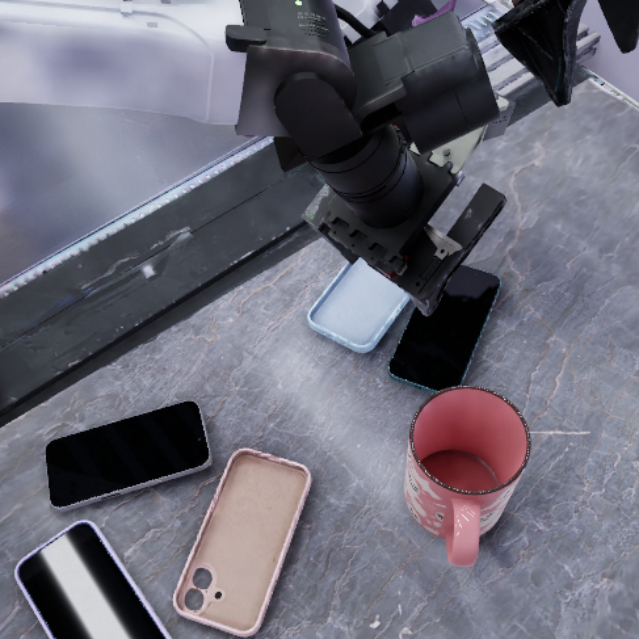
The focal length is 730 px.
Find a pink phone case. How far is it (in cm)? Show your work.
Pixel: (246, 575)
Opposite edges: (211, 626), (272, 455)
Size in pixels = √((272 - 211)² + (626 - 455)²) = 182 px
Physical size ≈ 15.4 cm
Distance = focal length × physical size / size in pixels = 730 × 15.4 / 182 = 61.8 cm
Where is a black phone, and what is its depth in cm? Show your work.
Pixel: (131, 441)
Opposite edges: (47, 478), (207, 431)
Size in pixels = √((207 - 47)² + (478 - 431)²) = 167 px
Physical size ≈ 14.7 cm
Distance = focal length × physical size / size in pixels = 730 × 14.7 / 167 = 64.3 cm
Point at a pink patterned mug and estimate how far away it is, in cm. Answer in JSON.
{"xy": [442, 470], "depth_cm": 64.6}
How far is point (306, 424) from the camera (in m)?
0.679
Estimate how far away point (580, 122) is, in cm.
85.0
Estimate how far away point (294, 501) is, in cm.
64.0
